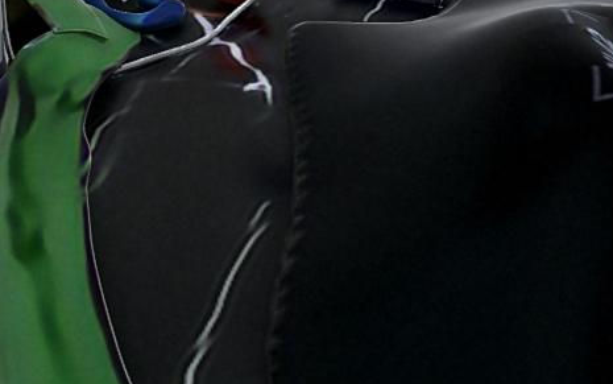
distance from camera to the point at (543, 331) - 50.1 cm
the point at (79, 352) z-depth - 51.3 cm
real distance the point at (79, 352) to the point at (266, 335) - 7.7 cm
farther one between the point at (538, 164) and the point at (125, 58) - The point at (125, 58)
lens-to-point at (218, 242) distance - 60.2 cm
distance from camera to the point at (508, 70) - 60.1 cm
sensor-to-point at (266, 335) distance - 54.3 cm
